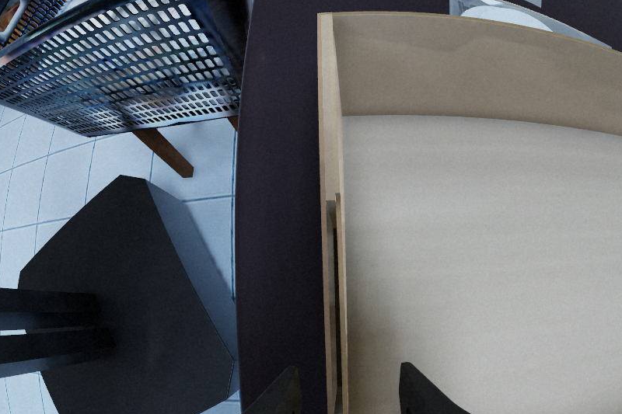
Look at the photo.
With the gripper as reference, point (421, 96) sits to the right.
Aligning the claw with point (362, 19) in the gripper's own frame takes 0.5 cm to the right and 11.8 cm up.
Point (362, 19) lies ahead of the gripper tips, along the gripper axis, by 4.7 cm.
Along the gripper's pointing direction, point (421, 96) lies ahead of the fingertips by 9.0 cm.
